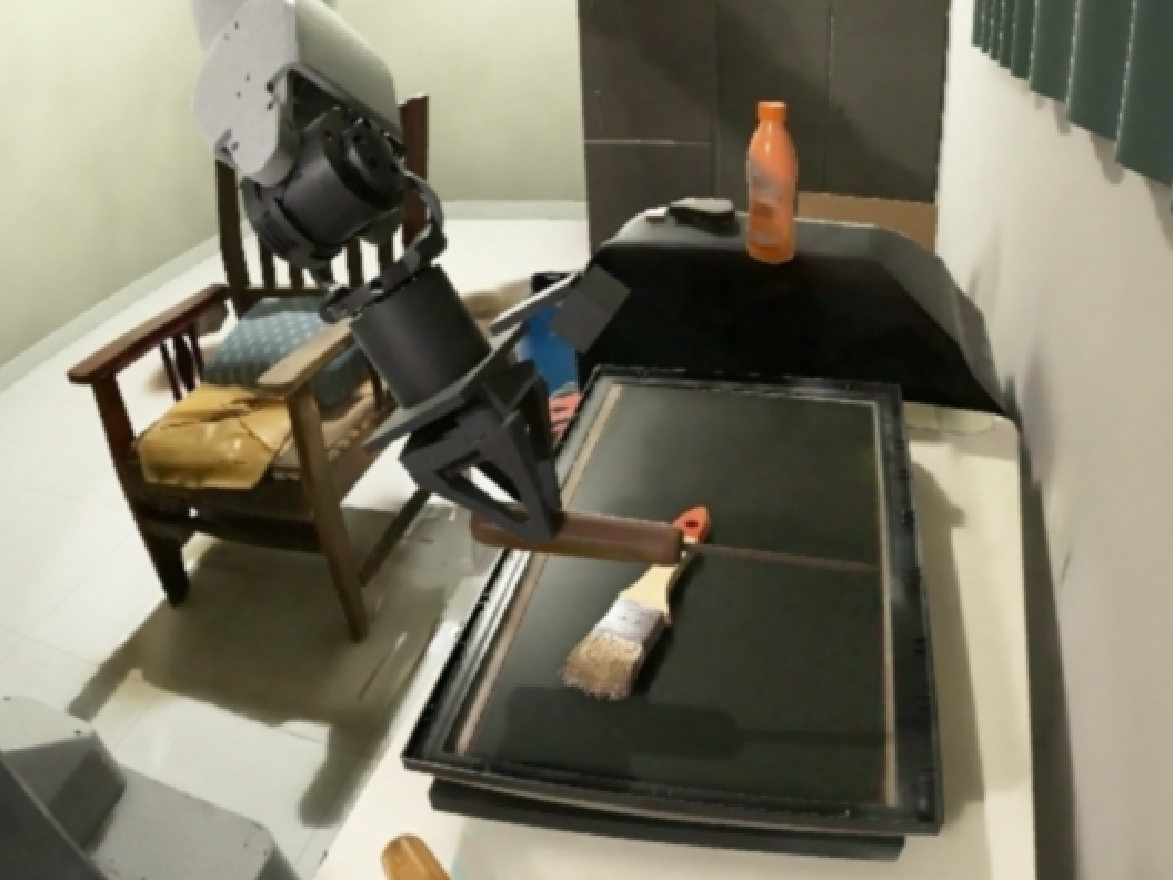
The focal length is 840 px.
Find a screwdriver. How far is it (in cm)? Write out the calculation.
Position in the image: (578, 534)
Edges: (468, 521), (877, 567)
Apparent size = sqrt((877 - 468)^2 + (567 - 521)^2) = 412 px
Real size: about 22.4 cm
Distance = focal length * real size / apparent size = 840 * 22.4 / 412 = 45.7 cm
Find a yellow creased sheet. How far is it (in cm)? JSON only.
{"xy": [247, 436], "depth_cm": 143.5}
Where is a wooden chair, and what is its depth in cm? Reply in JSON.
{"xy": [312, 518], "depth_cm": 141.4}
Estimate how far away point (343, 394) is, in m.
1.548
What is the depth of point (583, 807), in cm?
40.8
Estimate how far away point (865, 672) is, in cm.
46.2
